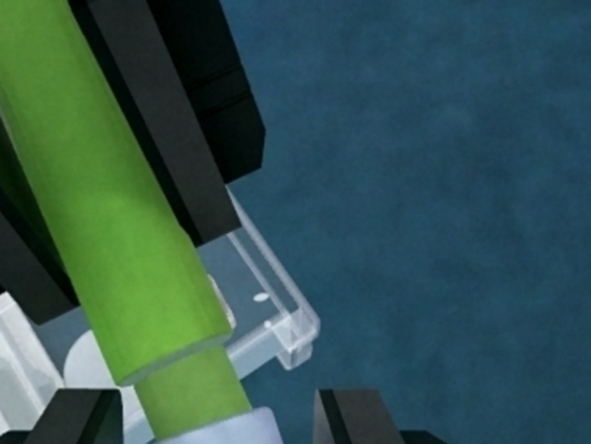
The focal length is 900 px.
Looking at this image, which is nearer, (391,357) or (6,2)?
(6,2)

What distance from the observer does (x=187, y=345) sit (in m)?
0.096

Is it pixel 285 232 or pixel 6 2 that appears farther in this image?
pixel 285 232

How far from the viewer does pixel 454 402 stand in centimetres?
39.8

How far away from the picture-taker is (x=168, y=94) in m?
0.091

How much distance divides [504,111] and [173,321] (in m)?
0.361

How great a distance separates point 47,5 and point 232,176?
0.030m

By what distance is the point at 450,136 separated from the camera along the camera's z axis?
0.431 m

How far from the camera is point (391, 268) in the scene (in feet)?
1.357

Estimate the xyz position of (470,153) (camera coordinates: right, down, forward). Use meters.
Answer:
(0.081, -0.032, 0.428)

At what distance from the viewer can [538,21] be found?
0.446 meters

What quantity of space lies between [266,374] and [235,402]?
0.307 meters

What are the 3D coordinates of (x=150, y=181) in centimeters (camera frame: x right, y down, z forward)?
(-1.7, -0.5, 10.2)

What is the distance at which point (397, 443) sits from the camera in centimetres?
8.6

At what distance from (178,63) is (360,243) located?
327 mm

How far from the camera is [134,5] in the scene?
0.083 m

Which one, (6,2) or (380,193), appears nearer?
(6,2)

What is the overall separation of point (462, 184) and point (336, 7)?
0.355 ft

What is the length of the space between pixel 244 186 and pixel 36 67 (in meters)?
0.322

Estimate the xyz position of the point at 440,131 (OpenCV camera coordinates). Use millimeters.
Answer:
(68, -42, 431)

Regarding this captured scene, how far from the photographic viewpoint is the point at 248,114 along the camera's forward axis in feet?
0.333
